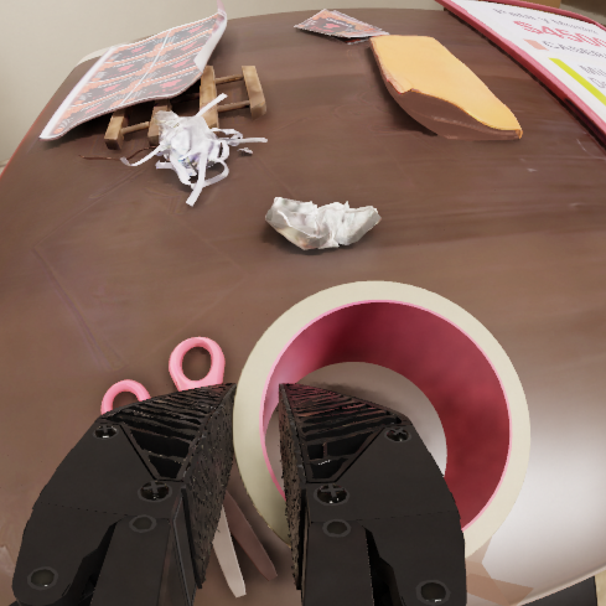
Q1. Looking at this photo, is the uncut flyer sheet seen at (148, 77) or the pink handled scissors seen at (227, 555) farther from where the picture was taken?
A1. The uncut flyer sheet

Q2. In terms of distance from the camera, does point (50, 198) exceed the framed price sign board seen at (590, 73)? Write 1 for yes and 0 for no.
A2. 0

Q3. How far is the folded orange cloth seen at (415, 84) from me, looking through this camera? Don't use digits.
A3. Three hundred sixty millimetres

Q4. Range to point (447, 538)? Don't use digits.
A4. Forty-eight millimetres

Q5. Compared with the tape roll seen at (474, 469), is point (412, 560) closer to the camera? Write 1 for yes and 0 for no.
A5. 1

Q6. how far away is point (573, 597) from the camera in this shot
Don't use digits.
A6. Four hundred sixty millimetres

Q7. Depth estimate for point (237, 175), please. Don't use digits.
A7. Three hundred nine millimetres

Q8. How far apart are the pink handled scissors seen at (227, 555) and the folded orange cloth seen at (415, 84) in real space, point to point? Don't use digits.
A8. Four hundred fifteen millimetres

